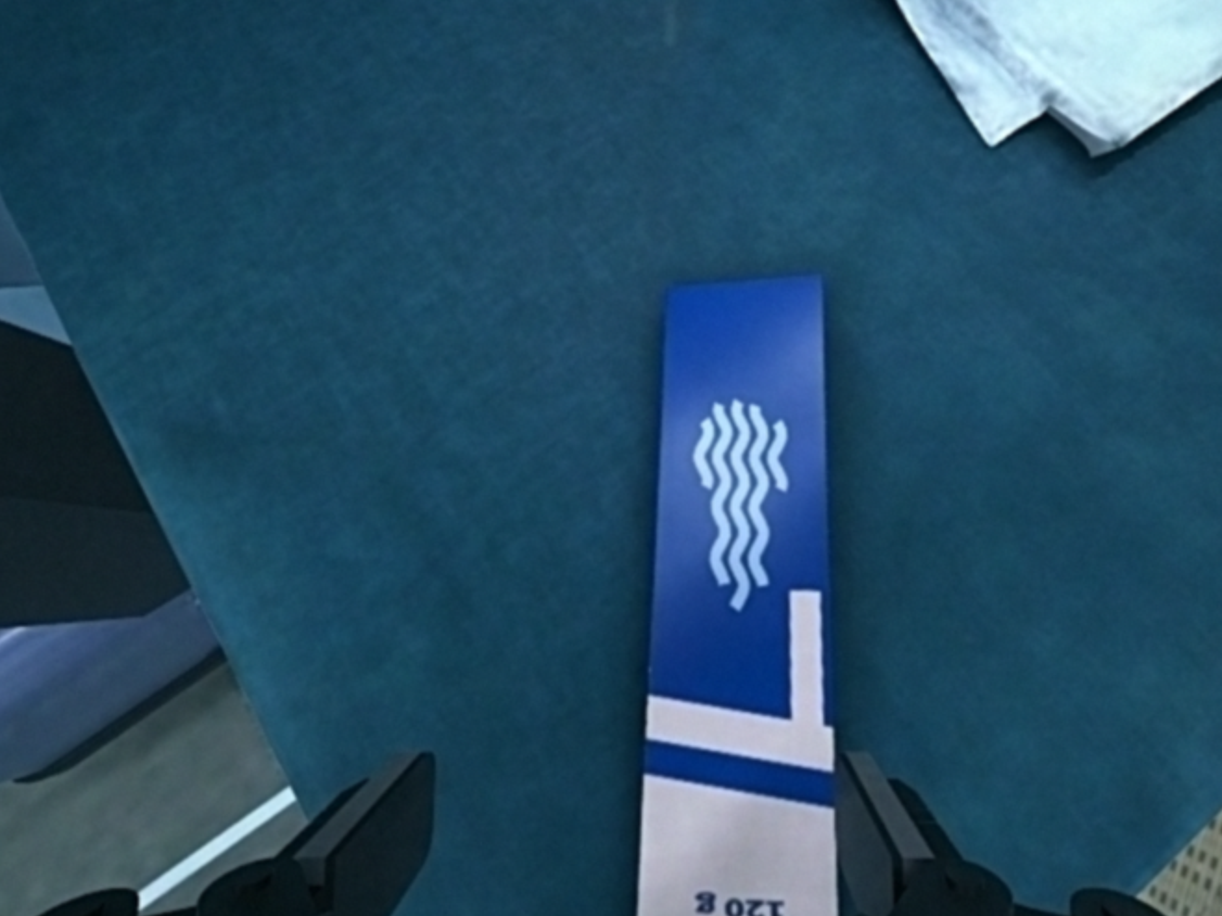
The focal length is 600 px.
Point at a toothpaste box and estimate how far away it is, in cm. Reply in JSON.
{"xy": [757, 801], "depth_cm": 16.7}
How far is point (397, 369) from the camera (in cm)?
22.1
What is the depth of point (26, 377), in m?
0.378
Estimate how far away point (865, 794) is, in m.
0.110
